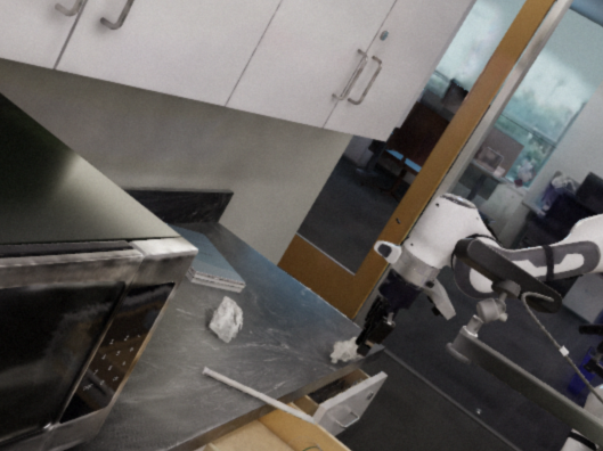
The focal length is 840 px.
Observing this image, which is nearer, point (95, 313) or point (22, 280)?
point (22, 280)

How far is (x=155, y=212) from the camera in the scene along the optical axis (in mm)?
2086

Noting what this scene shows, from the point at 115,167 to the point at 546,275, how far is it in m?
0.96

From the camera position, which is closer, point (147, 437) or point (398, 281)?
point (147, 437)

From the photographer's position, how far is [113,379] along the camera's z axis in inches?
43.22

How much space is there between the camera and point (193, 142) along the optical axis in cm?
207.5

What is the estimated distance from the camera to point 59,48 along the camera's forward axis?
3.377ft

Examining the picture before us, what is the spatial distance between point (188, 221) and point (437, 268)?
2.903 feet

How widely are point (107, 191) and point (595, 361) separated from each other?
1.74m

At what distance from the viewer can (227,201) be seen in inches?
93.23

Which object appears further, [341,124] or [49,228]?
[341,124]

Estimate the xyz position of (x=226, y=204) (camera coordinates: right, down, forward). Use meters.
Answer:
(-0.212, -0.059, 2.375)

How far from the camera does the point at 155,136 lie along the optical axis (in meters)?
1.93

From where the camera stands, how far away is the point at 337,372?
1.92 meters

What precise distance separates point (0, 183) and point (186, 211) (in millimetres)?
1267

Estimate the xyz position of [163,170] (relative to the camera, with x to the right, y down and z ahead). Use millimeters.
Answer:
(-332, -133, 2038)

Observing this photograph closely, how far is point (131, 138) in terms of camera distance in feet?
6.09
